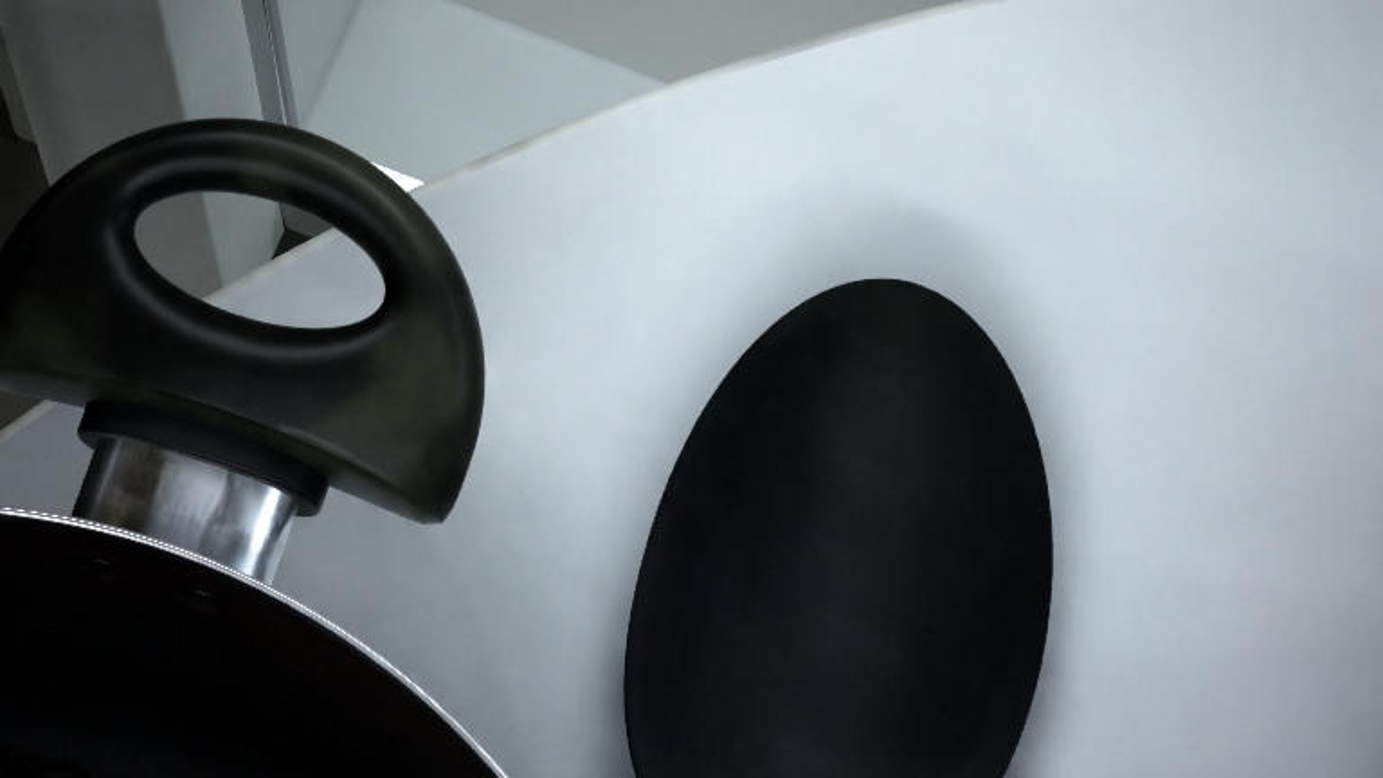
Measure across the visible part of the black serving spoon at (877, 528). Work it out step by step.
True size ≈ 7.0 cm
Edge pixels: (650, 528), (1051, 528)
Size in pixels = 1051 - 650 = 401 px
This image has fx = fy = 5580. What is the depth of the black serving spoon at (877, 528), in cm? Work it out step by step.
Depth = focal length × true size / size in pixels = 5580 × 7.0 / 401 = 97.4 cm
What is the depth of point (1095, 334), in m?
1.00
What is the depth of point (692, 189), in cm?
101.1
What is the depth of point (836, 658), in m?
0.98
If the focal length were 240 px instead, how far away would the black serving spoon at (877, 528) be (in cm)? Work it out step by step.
Depth = focal length × true size / size in pixels = 240 × 7.0 / 401 = 4.2 cm
